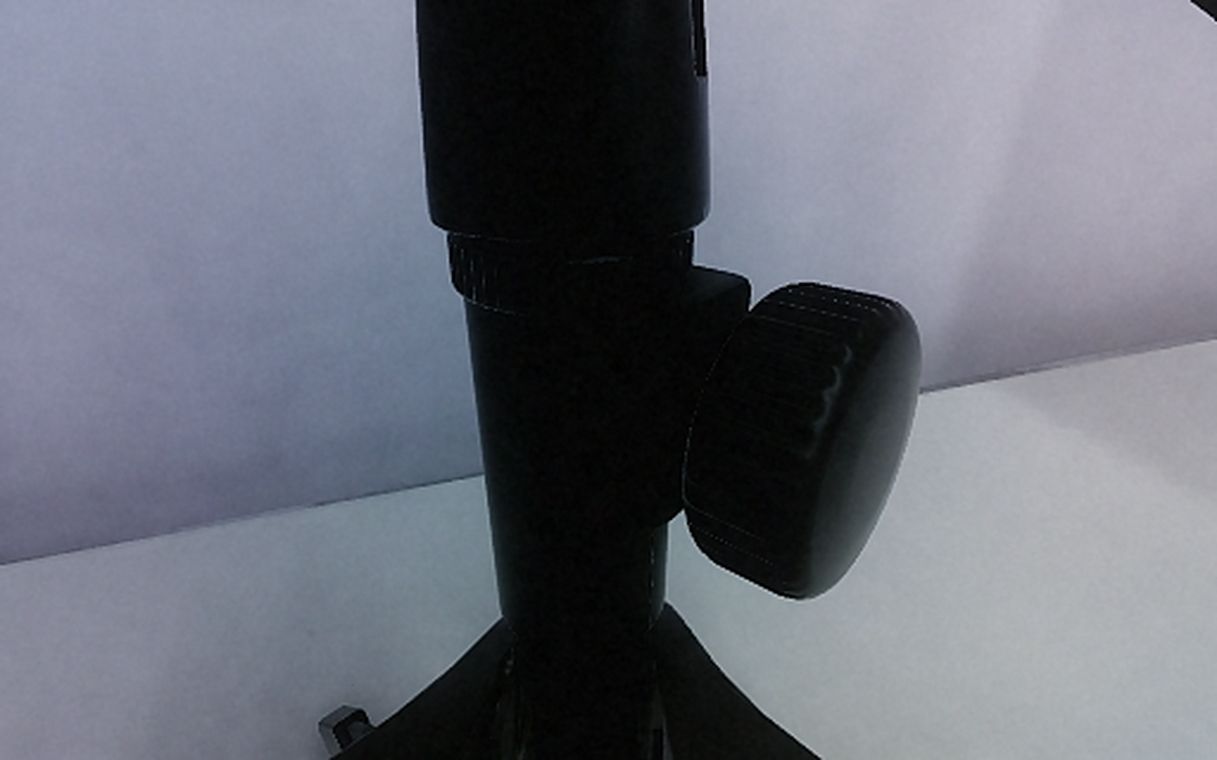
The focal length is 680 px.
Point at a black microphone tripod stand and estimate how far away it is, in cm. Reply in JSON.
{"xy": [590, 473], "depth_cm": 5.6}
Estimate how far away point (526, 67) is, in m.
0.04
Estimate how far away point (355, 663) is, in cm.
21.7
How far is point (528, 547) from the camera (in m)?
0.06
